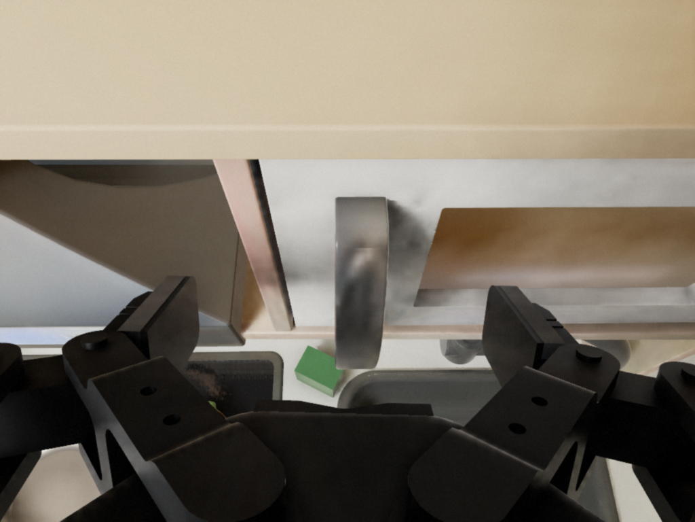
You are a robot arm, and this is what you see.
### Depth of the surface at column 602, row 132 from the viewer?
about 0.103 m

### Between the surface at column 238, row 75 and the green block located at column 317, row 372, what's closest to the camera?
the surface at column 238, row 75

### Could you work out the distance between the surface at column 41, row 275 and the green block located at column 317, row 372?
about 0.283 m

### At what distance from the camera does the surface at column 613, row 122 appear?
about 0.103 m

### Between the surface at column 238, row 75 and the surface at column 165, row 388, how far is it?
about 0.066 m

